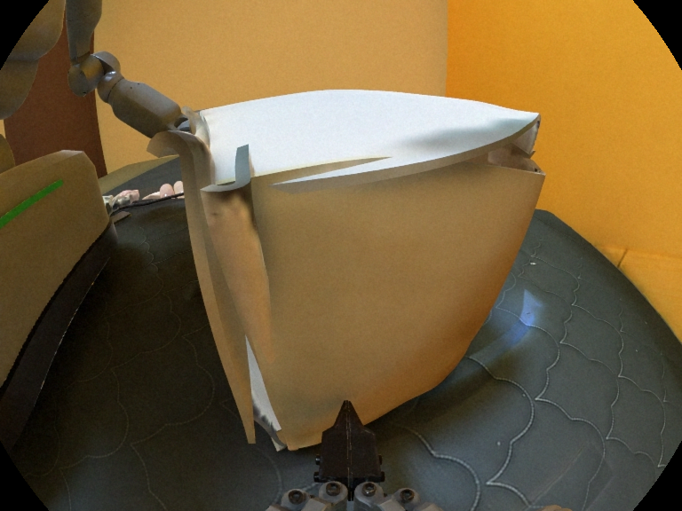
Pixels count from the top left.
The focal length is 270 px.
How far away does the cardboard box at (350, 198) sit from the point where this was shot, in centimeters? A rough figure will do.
7 centimeters.
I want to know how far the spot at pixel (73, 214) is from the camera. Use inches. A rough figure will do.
10 inches.
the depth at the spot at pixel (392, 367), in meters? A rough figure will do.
0.14 meters.
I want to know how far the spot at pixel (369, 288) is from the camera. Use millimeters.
91 millimeters.
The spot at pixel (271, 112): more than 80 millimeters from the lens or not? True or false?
True.
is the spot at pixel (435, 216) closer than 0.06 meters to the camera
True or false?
False.
